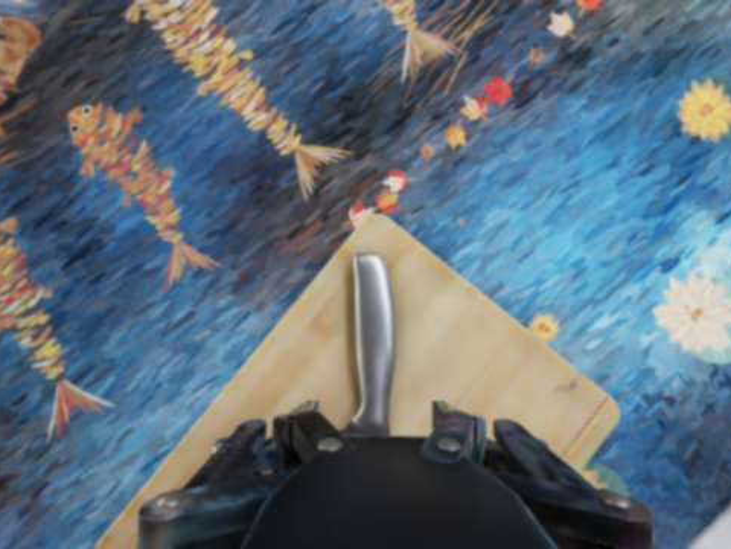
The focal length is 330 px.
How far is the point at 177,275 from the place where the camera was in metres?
0.260

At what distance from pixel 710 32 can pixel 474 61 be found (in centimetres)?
19.5

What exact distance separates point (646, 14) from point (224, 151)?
0.363 m

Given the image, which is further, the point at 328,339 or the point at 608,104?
the point at 608,104

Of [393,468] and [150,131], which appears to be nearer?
[393,468]

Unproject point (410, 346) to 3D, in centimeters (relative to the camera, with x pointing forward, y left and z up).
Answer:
(24.2, -3.2, -5.3)

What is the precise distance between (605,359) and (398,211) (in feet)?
0.647

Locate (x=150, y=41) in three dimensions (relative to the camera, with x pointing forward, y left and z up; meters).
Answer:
(0.271, 0.177, 0.191)

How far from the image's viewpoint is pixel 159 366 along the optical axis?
256 millimetres

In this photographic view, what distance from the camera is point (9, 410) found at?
253 mm

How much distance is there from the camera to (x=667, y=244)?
0.866 feet

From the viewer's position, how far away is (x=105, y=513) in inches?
9.82

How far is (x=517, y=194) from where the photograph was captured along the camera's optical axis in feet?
0.871

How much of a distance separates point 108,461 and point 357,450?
27.1cm

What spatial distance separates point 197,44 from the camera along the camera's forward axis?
0.888 ft

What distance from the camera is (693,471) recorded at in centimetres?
25.4

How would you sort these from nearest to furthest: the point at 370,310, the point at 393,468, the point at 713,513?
the point at 393,468 → the point at 370,310 → the point at 713,513
